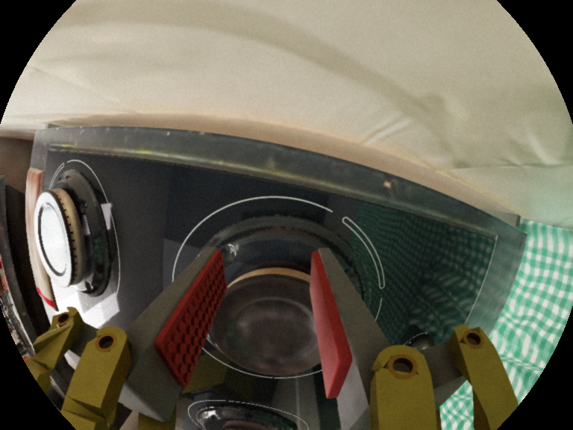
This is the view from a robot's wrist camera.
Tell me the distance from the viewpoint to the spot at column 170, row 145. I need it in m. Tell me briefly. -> Approximately 0.148 m.
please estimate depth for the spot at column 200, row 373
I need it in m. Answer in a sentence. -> It's 0.174 m away.
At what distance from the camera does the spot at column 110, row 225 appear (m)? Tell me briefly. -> Roughly 0.153 m from the viewpoint.
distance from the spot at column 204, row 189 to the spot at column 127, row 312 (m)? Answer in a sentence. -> I'd say 0.174 m.
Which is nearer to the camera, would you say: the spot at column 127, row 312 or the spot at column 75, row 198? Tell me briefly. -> Closer: the spot at column 75, row 198
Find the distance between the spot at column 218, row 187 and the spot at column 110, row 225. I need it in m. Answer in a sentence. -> They're about 0.129 m apart.
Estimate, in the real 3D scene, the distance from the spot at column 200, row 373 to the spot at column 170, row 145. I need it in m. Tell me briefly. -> Somewhere around 0.242 m.
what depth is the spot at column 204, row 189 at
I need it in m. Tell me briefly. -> About 0.149 m from the camera.
